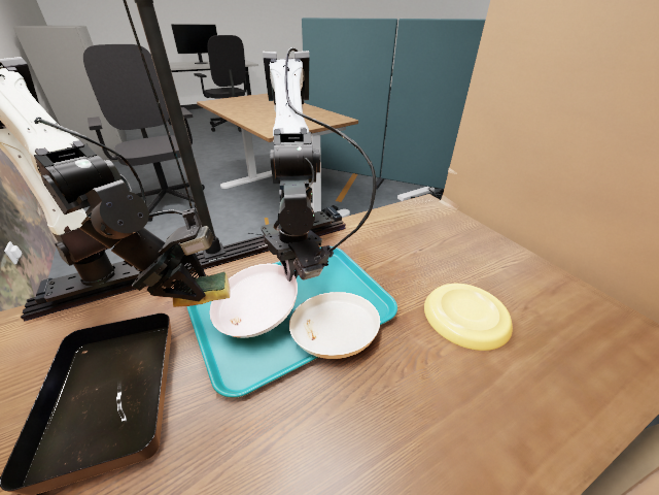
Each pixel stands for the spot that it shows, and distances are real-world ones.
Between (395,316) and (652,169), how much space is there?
23.16 inches

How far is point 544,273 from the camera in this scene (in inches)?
32.01

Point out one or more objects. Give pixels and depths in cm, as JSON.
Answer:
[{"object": "pale pink plate", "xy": [265, 289], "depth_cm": 67.1}, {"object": "black tray", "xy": [67, 437], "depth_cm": 47.8}, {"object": "yellow plate", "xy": [480, 317], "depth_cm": 66.3}]

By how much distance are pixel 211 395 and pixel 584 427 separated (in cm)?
62.0

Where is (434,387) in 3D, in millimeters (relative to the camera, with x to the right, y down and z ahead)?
(187, 250, 558)

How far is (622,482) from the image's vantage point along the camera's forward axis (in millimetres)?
514

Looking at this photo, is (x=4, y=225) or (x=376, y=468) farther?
(x=4, y=225)

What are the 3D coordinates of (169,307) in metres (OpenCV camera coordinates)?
(-0.363, 0.137, 0.706)

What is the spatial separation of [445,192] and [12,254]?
2050 millimetres

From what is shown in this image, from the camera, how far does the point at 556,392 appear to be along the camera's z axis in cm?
55.2

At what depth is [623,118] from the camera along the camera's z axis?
2.094ft

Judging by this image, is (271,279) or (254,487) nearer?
(254,487)

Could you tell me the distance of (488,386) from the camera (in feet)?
1.838

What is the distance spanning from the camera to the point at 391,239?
3.065 feet

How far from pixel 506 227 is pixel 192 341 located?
2.973ft

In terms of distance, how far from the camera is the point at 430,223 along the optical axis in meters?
1.013

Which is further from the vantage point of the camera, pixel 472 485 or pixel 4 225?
pixel 4 225

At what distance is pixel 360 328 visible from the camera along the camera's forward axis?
0.635 metres
